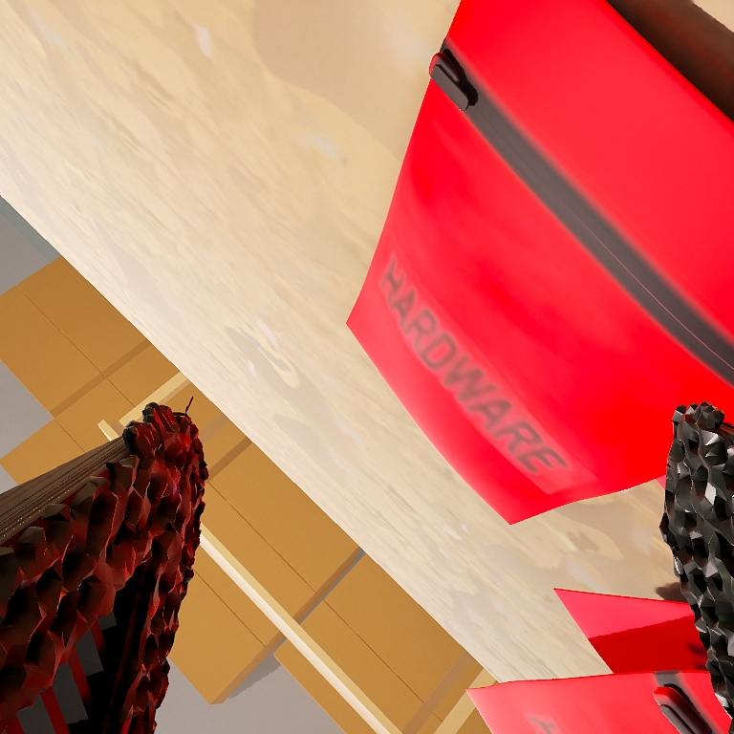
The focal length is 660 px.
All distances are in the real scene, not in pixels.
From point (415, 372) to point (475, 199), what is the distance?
0.338ft

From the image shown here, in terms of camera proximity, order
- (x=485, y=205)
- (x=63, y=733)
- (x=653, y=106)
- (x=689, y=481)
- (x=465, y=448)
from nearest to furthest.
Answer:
(x=63, y=733) → (x=689, y=481) → (x=653, y=106) → (x=485, y=205) → (x=465, y=448)

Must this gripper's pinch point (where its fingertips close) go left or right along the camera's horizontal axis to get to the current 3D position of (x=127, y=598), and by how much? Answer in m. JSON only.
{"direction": "left", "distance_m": 0.038}

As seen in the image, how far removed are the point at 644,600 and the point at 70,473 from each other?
6.73 inches

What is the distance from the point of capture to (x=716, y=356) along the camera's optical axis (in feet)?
0.470

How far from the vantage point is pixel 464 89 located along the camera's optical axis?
6.12 inches

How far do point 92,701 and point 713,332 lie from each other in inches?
5.18

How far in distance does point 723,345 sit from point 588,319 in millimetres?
31

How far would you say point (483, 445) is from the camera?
254 millimetres

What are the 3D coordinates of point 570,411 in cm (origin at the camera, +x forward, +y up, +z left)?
(18.7, -1.3, -5.8)

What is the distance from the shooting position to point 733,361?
0.464 ft

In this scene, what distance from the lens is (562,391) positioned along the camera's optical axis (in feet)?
0.603

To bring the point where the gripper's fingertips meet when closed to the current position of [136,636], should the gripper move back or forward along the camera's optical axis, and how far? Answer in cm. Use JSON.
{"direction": "back", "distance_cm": 2.2}

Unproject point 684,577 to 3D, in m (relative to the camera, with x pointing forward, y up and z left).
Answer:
(0.090, -0.029, -0.043)

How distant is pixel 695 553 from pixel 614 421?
0.094 m

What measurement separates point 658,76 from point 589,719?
15.1 cm

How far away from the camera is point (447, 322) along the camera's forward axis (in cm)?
22.0

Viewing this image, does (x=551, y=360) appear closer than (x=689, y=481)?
No

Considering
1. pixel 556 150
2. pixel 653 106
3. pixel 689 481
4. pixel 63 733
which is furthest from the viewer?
pixel 556 150

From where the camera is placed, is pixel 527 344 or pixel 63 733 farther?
pixel 527 344

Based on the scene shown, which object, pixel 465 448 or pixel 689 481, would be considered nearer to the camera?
pixel 689 481

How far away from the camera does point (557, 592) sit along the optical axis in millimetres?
226

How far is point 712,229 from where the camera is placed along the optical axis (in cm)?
12.8

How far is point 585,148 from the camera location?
13.9cm

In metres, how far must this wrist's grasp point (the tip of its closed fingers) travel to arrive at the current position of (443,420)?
0.170

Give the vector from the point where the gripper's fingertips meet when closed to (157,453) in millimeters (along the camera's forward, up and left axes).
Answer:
(-16, 2, 35)

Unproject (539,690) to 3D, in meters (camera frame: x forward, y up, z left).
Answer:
(0.193, -0.095, -0.051)
